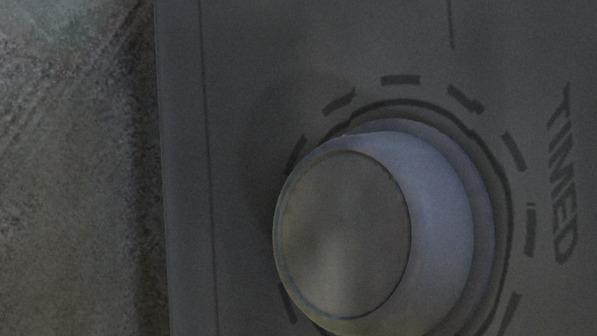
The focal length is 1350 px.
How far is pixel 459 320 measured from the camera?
33.9 cm

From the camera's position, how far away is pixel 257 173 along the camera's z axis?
1.278 ft

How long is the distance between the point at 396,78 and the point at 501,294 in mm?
65

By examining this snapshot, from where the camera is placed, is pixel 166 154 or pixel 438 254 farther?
pixel 166 154

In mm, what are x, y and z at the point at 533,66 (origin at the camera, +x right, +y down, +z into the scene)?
(58, -25, 333)

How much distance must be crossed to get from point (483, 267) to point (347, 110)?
62 mm

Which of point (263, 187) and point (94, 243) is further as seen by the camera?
point (94, 243)

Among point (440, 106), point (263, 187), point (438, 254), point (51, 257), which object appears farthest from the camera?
point (51, 257)

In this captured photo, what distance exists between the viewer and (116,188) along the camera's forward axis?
470mm

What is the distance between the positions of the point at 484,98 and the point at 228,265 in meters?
0.10

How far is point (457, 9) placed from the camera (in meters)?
0.35

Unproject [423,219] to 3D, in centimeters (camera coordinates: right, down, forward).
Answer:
(3.0, 1.2, 32.6)

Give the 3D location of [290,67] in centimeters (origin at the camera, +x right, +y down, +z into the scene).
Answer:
(-0.2, -2.9, 38.4)

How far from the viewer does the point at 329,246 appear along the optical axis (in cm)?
34.1

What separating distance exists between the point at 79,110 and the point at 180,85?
7.4cm

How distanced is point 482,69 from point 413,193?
39 mm

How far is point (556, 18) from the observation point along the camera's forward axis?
330 mm

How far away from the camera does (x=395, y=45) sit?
0.36m

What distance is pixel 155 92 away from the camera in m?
0.47

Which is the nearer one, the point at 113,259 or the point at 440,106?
the point at 440,106

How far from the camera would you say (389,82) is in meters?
0.36

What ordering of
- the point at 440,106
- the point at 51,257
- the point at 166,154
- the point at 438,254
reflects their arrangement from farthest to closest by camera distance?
the point at 51,257, the point at 166,154, the point at 440,106, the point at 438,254

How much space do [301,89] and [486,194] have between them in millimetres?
69
